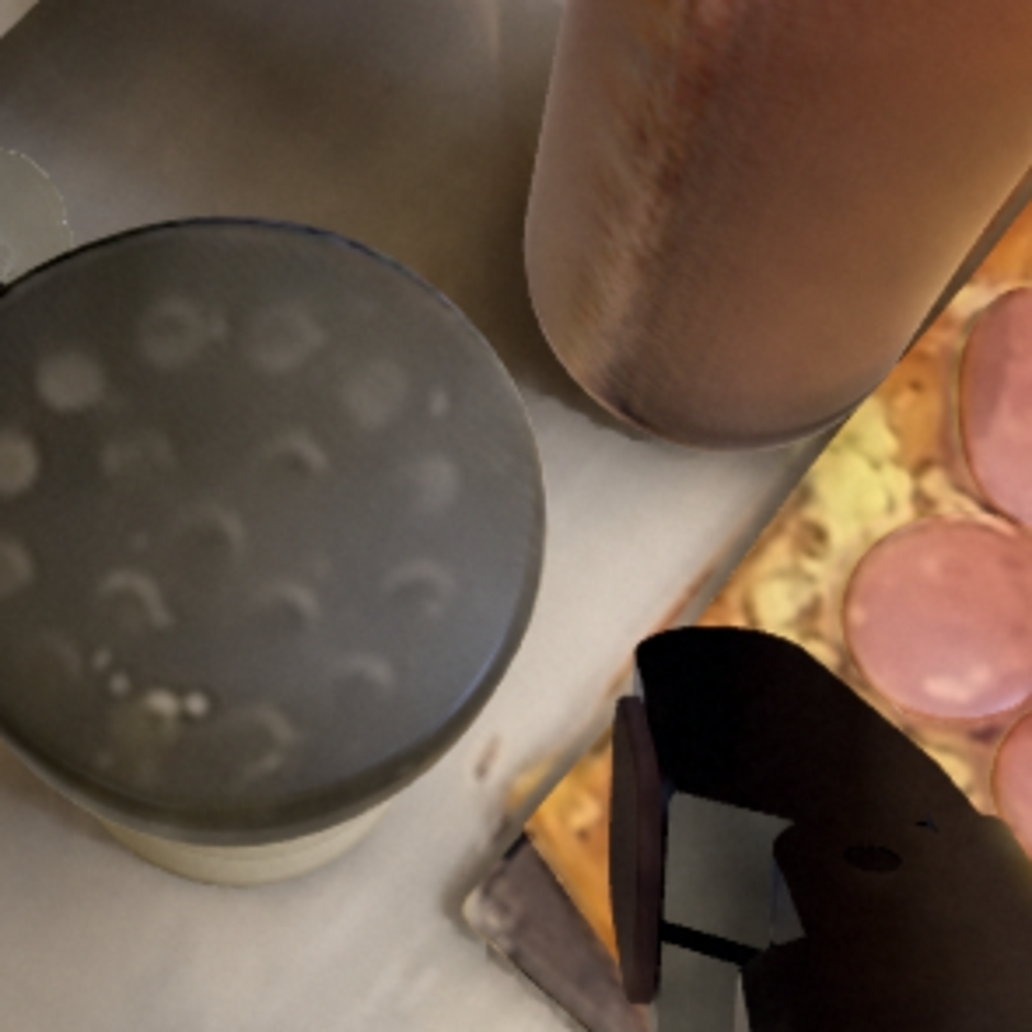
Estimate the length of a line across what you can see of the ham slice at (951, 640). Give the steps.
Physical span ≈ 3.7 cm
Opposite edges: (951, 511), (951, 723)
Apparent span = 723 - 511 = 212 px
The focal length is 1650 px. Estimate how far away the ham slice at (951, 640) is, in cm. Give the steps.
Distance from the camera = focal length × physical span / apparent span = 1650 × 3.7 / 212 = 28.8 cm
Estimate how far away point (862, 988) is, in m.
0.13
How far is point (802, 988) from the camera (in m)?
0.13
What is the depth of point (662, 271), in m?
0.25
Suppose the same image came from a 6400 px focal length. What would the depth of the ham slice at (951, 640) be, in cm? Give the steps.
Distance from the camera = focal length × physical span / apparent span = 6400 × 3.7 / 212 = 111.7 cm
